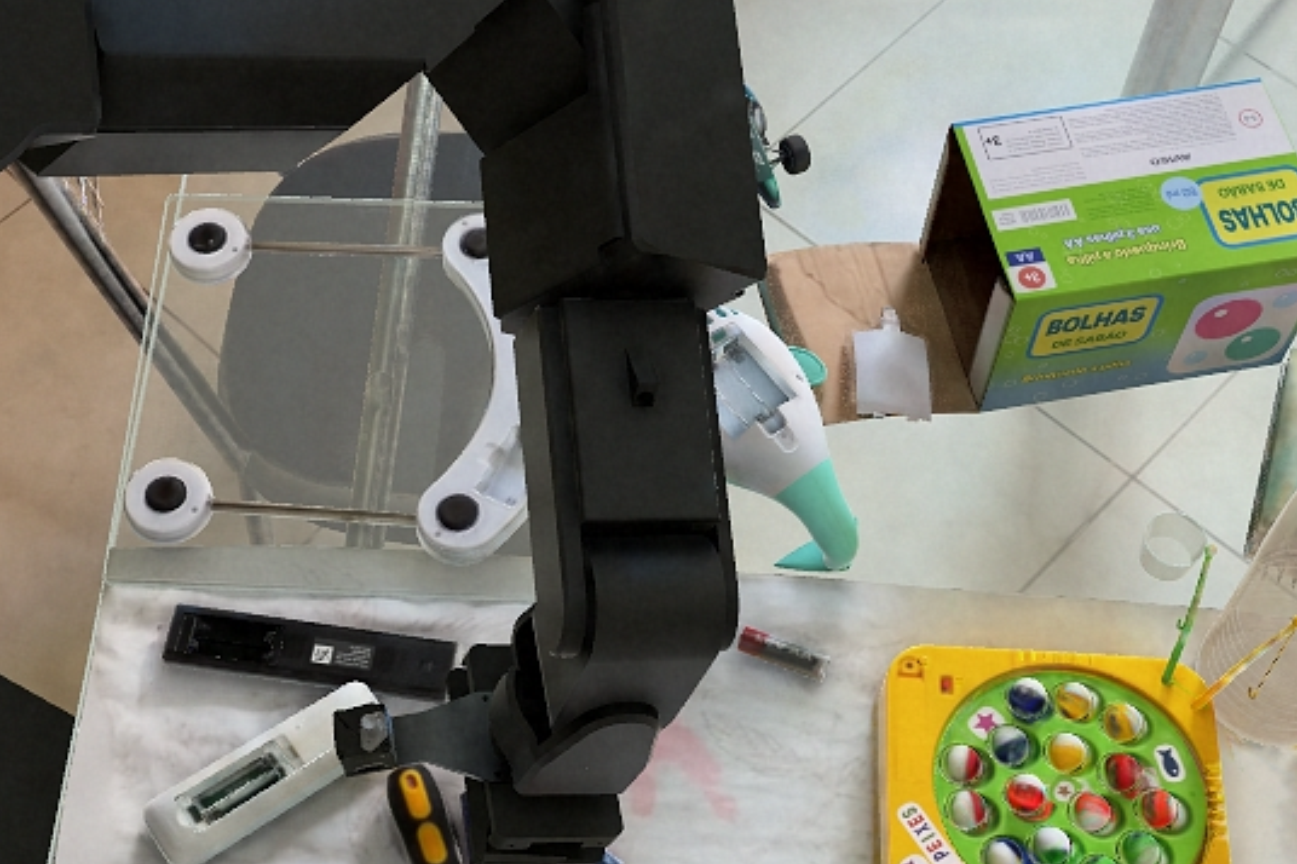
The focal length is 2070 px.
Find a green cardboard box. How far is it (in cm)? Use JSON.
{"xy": [1087, 286], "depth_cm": 112.0}
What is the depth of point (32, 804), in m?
1.657
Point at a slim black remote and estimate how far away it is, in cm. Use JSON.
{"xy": [349, 661], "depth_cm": 113.0}
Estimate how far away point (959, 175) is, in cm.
122.0
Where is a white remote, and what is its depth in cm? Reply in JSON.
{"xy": [277, 773], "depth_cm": 109.8}
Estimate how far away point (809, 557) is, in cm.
115.9
